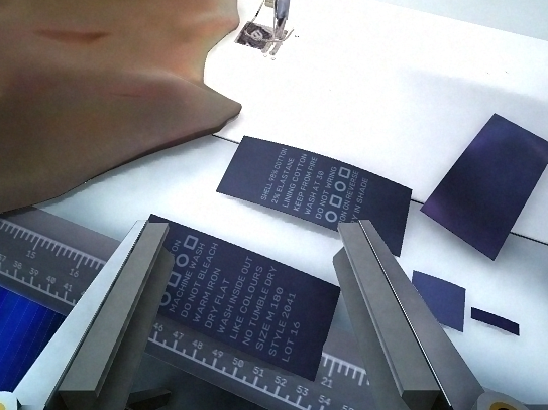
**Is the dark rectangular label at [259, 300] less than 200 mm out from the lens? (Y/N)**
Y.

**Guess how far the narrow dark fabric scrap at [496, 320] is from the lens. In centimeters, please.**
14.5 cm.

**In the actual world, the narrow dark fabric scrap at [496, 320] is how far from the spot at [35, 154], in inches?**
9.4 in.

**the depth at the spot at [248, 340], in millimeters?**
133 mm.

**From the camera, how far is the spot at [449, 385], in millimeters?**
68 mm.

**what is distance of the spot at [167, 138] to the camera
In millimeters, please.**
170 mm.

